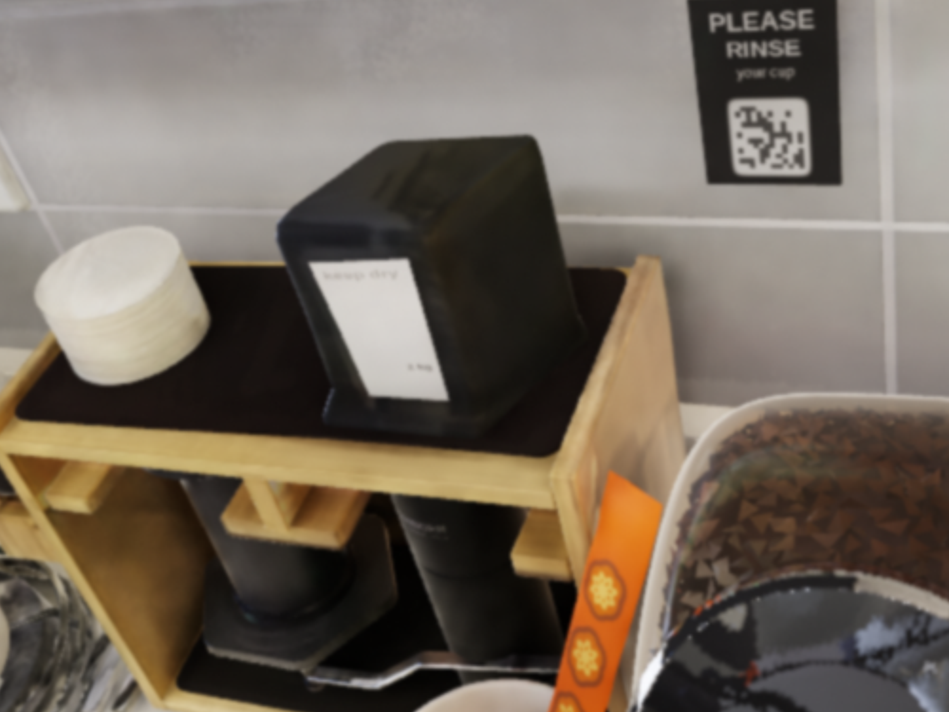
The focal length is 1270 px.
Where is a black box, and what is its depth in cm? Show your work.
Position in the image: (403, 314)
Edges: (394, 140), (470, 438)
Size in pixels = √((470 − 394)² + (438 − 140)²) = 308 px
Actual size ≈ 10.5 cm
Depth = focal length × actual size / size in pixels = 1270 × 10.5 / 308 = 43.3 cm
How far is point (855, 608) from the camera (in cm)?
34.6
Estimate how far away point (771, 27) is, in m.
0.422
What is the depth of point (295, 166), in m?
0.544
